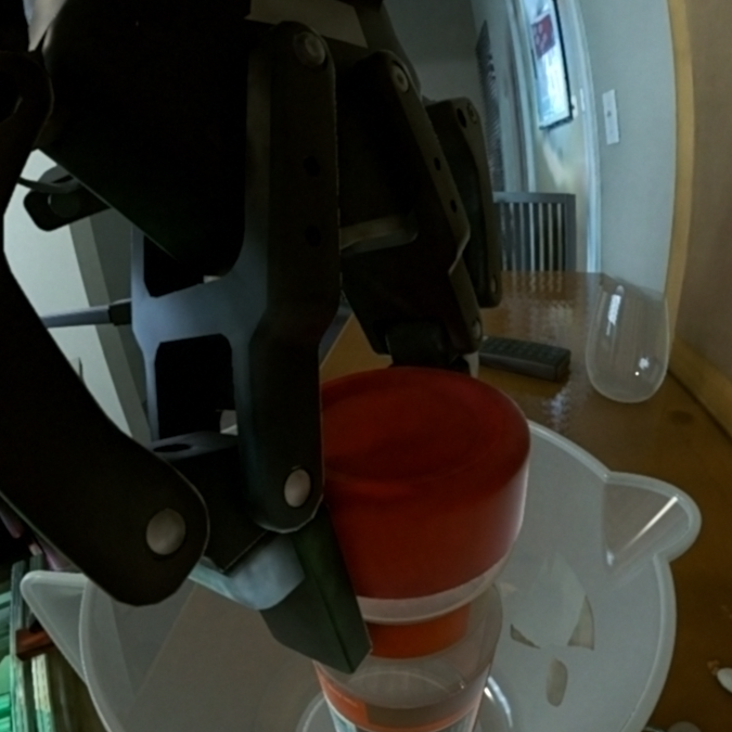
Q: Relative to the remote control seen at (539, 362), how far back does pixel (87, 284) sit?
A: 1.006 metres
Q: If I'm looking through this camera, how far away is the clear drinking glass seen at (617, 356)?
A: 0.350 metres
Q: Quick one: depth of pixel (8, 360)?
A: 0.028 metres
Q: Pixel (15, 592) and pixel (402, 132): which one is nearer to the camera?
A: pixel (402, 132)
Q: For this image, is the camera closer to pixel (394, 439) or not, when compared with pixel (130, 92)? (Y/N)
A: N
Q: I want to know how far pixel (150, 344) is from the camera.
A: 0.064 metres
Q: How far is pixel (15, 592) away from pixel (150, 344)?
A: 0.411 metres
